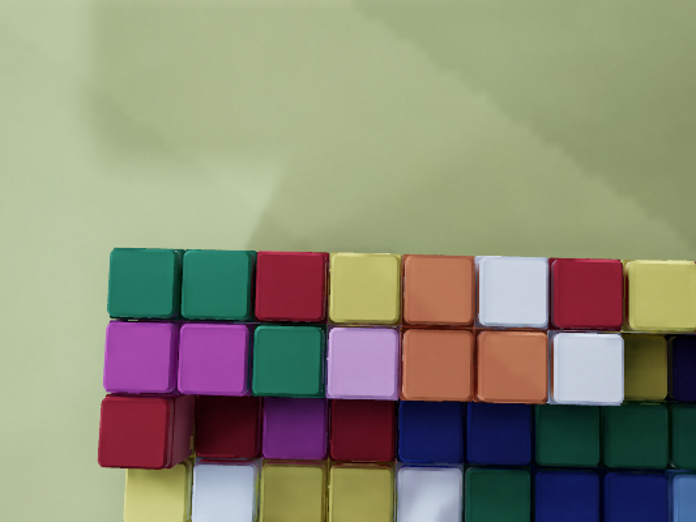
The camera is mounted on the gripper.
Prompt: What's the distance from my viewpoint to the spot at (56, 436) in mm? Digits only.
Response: 153

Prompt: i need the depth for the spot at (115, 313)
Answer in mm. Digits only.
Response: 87

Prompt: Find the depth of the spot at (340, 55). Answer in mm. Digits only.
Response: 158

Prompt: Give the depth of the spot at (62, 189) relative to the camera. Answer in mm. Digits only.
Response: 158

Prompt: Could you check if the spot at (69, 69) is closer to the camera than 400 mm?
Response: yes

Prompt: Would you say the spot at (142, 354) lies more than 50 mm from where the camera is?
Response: yes

